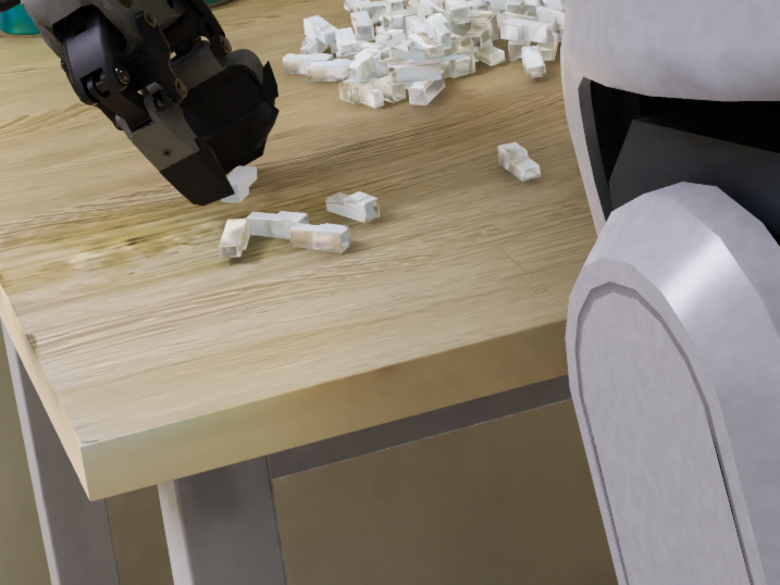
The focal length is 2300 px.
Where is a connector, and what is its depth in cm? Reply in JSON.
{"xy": [541, 33], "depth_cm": 115.7}
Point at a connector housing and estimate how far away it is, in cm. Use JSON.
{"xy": [412, 69], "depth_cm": 112.8}
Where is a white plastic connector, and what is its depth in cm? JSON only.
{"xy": [358, 204], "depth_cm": 99.9}
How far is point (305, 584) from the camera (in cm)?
160.8
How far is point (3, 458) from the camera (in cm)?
151.3
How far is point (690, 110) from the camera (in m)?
0.713
